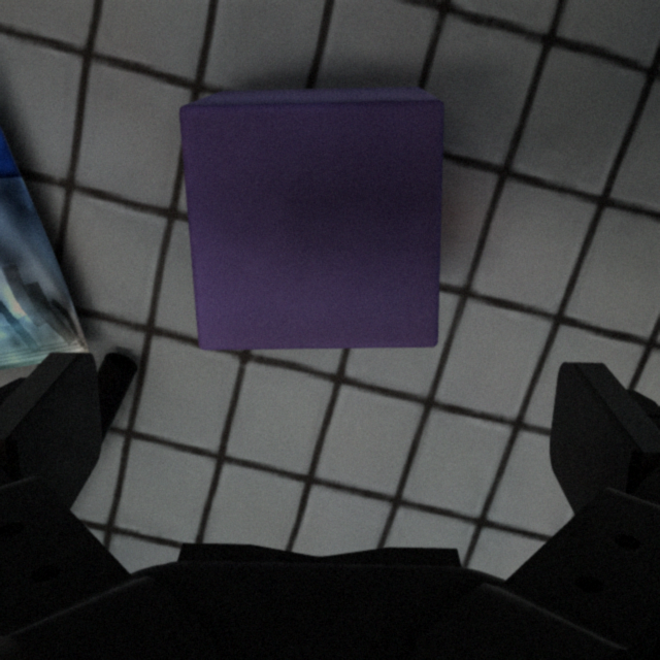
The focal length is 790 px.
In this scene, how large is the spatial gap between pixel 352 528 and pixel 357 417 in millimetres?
52

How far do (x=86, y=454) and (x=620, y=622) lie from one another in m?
0.10

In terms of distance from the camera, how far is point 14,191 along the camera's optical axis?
27.2 centimetres

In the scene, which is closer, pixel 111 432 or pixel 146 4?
pixel 146 4

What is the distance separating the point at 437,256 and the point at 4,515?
6.28 inches

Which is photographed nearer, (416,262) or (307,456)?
(416,262)

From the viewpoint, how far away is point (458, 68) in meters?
0.27

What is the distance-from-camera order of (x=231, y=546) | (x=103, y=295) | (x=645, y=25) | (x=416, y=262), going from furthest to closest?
(x=103, y=295) > (x=645, y=25) > (x=416, y=262) > (x=231, y=546)

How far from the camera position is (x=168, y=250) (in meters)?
0.30

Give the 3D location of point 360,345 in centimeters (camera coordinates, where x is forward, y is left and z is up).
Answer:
(23.2, -0.9, -0.5)

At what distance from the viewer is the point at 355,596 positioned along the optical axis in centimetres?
8.0

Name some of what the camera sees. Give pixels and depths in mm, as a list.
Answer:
- purple cube (263,201): 218 mm

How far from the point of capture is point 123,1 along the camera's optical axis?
0.27m

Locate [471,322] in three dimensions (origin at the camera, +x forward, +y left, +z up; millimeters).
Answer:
(303, -54, 3)

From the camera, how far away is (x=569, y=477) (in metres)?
0.14

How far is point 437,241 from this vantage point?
0.725 feet

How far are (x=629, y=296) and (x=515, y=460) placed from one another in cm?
7.9

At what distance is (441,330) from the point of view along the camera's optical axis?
304 millimetres
